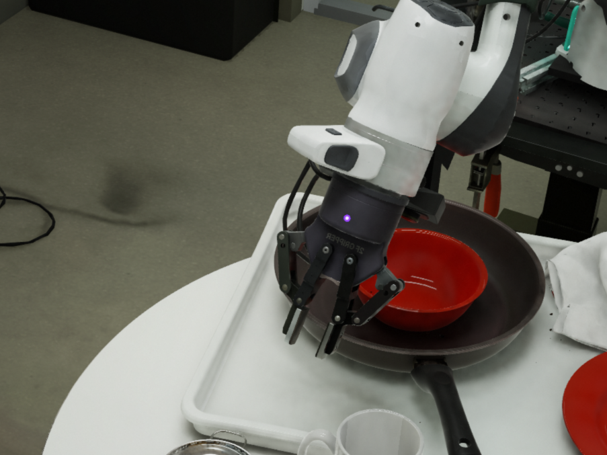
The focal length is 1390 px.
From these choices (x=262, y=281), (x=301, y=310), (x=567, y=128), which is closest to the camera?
(x=301, y=310)

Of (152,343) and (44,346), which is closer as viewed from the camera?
(152,343)

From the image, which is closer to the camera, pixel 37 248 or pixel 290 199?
pixel 290 199

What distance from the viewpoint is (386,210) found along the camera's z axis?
1.298 metres

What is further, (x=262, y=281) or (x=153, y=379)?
(x=262, y=281)

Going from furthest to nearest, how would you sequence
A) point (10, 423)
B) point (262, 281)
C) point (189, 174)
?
point (189, 174)
point (10, 423)
point (262, 281)

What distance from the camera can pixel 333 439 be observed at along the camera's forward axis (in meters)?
1.323

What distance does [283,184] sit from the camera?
10.359 ft

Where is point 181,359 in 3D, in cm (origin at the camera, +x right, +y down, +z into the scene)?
(-13.3, 14.5, 153.0)

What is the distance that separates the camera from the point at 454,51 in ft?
4.174

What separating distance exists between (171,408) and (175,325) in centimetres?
14.0

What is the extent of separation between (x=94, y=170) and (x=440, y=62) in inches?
78.11

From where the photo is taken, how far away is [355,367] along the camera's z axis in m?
1.532

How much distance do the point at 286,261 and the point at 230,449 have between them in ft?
0.623

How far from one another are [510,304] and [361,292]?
19.3cm

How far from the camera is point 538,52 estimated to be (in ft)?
6.510

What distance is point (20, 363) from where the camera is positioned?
8.522 feet

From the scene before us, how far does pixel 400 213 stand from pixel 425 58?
15.0 centimetres

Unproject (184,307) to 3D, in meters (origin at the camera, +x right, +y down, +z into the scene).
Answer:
(-0.137, 0.092, 1.607)

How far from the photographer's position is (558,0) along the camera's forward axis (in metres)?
1.920

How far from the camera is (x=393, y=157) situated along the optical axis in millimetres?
1280

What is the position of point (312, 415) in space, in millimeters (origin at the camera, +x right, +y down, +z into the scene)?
(10, 197, 1464)

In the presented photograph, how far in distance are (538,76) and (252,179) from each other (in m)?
1.354
